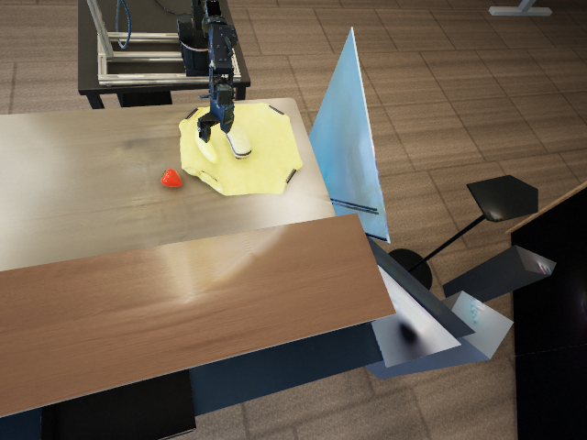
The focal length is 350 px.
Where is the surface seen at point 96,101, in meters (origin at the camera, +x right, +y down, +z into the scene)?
(-0.557, -0.336, 0.983)

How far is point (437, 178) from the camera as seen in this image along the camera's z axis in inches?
77.42

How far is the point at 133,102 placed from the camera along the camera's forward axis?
1239 mm

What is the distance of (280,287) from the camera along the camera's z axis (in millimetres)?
633

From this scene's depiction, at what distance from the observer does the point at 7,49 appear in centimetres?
186.9

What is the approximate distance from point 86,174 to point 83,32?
0.532m

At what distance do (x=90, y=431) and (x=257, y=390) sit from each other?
0.290 metres

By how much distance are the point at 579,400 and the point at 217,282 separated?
131.7 centimetres

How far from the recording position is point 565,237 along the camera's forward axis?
1.457 m

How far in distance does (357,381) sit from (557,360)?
0.745 meters

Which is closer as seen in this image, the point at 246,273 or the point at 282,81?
the point at 246,273

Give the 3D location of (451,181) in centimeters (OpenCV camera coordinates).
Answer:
(89.8, -21.6, 197.1)

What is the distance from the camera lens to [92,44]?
1009mm

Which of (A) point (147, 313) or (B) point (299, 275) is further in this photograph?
(B) point (299, 275)

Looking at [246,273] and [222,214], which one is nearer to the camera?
[246,273]

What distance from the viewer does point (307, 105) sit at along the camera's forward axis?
206.0 cm

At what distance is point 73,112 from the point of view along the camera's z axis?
2.828ft
